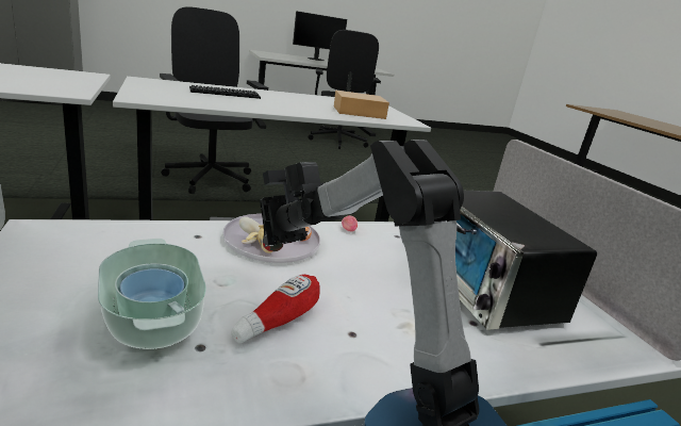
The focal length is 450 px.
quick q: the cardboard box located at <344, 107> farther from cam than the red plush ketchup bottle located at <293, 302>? yes
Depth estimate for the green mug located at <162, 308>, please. 82 cm
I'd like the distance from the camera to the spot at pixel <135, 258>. 96 cm
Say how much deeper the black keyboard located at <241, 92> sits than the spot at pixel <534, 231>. 134 cm
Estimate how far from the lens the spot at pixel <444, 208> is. 61 cm
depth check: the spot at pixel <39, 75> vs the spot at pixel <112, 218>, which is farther the spot at pixel <112, 218>
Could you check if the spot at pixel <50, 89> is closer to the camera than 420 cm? yes
